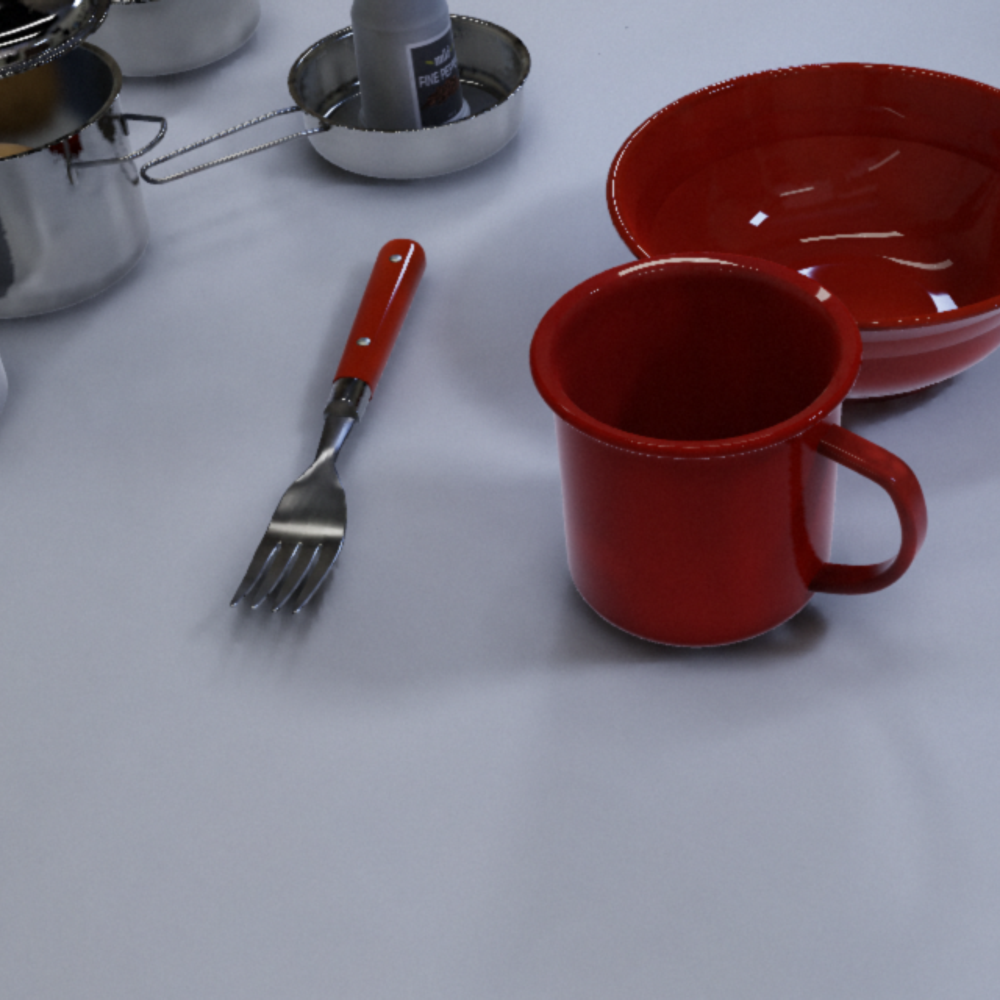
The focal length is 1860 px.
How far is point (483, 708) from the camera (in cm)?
52.5
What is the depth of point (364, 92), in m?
0.74
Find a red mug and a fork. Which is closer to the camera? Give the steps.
Red mug: at (735, 536), depth ≈ 50.6 cm
Fork: at (366, 347), depth ≈ 63.5 cm
Depths: 50.6 < 63.5
Answer: red mug
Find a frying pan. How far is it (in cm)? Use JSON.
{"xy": [494, 111], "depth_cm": 73.2}
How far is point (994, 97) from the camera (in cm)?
65.8
